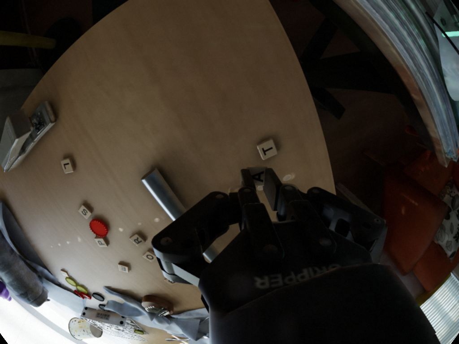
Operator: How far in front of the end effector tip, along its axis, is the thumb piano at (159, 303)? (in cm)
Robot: roughly 2.2 cm
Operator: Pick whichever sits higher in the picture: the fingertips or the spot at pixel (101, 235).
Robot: the fingertips
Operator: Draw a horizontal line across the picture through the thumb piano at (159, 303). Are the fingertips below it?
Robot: no
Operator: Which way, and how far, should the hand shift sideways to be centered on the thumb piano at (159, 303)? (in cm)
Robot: 15.8 cm left
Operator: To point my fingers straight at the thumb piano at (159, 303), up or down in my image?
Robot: down
